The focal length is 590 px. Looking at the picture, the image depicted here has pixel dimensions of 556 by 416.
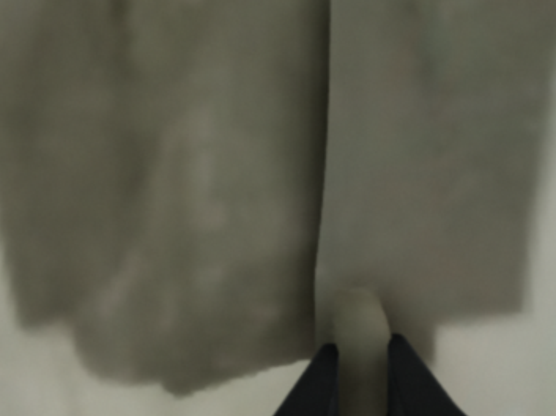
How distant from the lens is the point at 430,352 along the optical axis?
0.363 ft

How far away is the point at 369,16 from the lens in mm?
98

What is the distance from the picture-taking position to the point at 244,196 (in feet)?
0.361

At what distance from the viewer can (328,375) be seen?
0.091m

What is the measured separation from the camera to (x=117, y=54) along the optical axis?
0.109 meters

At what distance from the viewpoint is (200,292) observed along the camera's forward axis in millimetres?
111

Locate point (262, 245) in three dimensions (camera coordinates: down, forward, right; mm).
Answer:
(7, 110, -3)

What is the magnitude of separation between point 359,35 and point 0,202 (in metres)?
0.076

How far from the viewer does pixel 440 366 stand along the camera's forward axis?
0.112 meters

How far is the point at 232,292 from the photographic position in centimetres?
11.0

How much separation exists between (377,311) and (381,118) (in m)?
0.034

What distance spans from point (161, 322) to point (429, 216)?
0.056 m

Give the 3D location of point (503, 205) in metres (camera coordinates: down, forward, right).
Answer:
(0.000, 0.102, 0.041)

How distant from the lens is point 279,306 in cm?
11.2

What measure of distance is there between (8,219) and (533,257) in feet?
0.339

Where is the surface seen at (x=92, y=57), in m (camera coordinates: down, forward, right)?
(-0.029, 0.108, -0.037)
